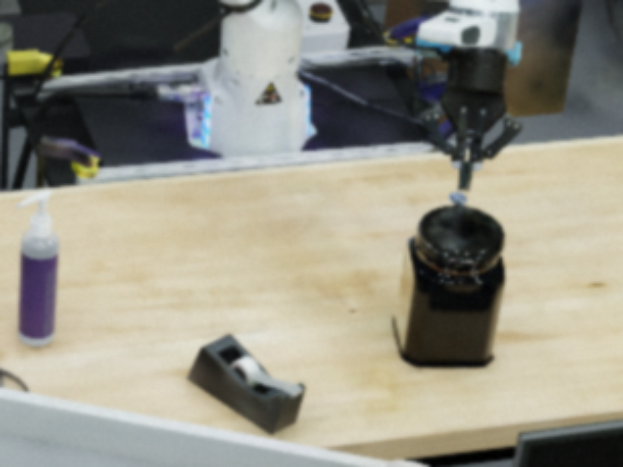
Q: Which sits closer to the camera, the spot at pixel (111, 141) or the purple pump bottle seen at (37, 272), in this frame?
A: the purple pump bottle seen at (37, 272)
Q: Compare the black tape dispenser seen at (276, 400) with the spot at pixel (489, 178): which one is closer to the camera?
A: the black tape dispenser seen at (276, 400)
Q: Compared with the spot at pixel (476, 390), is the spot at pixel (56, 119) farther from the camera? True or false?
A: true
